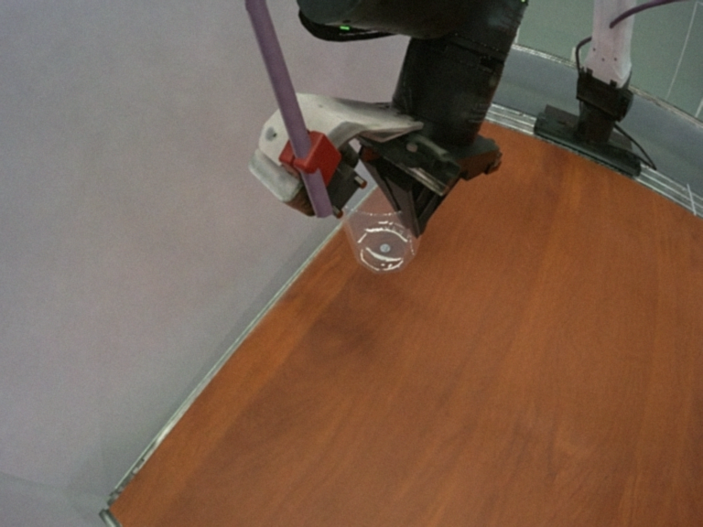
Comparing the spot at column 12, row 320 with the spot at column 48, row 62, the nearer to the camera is the spot at column 48, row 62.
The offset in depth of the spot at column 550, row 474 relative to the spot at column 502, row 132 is -0.282 meters.
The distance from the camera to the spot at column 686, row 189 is 0.403 meters.
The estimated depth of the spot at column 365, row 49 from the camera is 0.347 meters.
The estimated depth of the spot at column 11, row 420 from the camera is 0.149 meters.
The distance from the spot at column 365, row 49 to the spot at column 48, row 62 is 0.327 meters.
